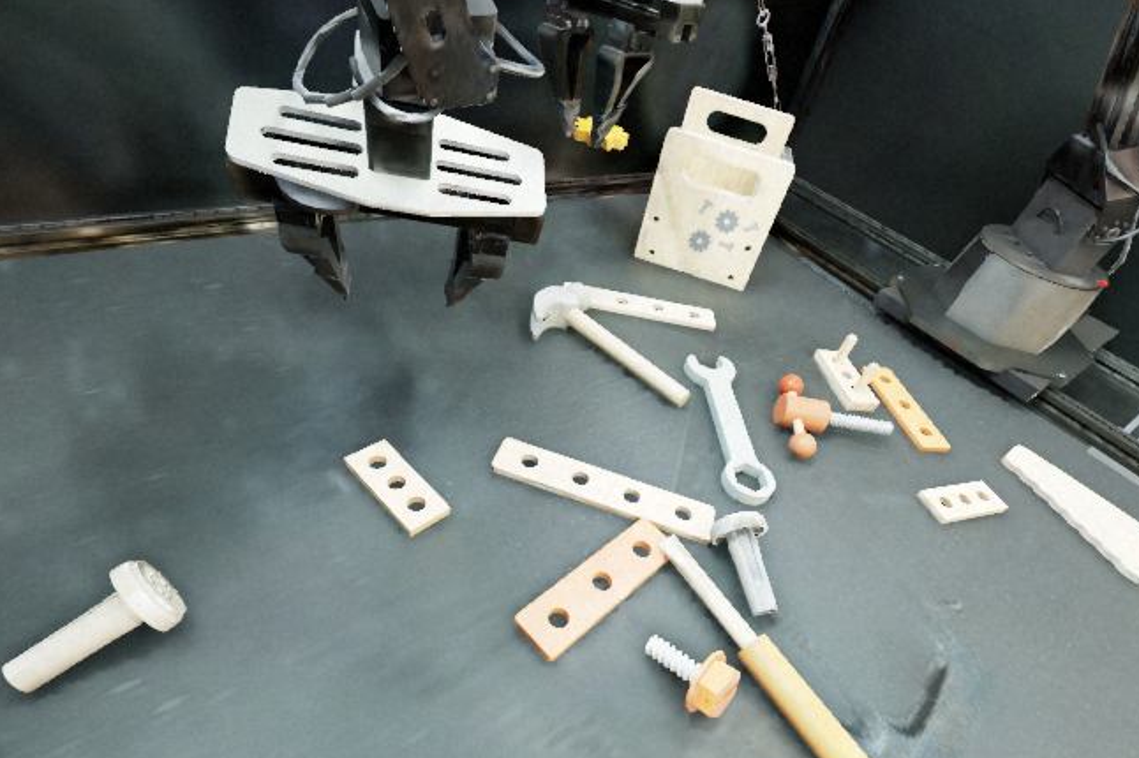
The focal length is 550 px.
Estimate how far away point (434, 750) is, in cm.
24.8
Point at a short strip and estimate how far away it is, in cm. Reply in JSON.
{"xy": [379, 489], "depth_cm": 33.0}
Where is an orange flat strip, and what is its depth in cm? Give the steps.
Position in the image: (633, 568)
Opposite edges: (578, 566), (614, 607)
Apparent size = sqrt((614 - 578)**2 + (607 - 566)**2) = 55 px
Actual size ~ 3.1 cm
Depth = focal length * actual size / apparent size = 550 * 3.1 / 55 = 31.0 cm
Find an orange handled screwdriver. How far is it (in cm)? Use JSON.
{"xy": [766, 654], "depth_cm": 29.1}
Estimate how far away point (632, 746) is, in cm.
26.6
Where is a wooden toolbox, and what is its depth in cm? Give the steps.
Position in the image: (699, 203)
Opposite edges: (657, 168), (778, 206)
Apparent size = sqrt((778 - 657)**2 + (206 - 168)**2) = 127 px
Actual size ~ 12.6 cm
Depth = focal length * actual size / apparent size = 550 * 12.6 / 127 = 54.6 cm
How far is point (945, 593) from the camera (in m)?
0.371
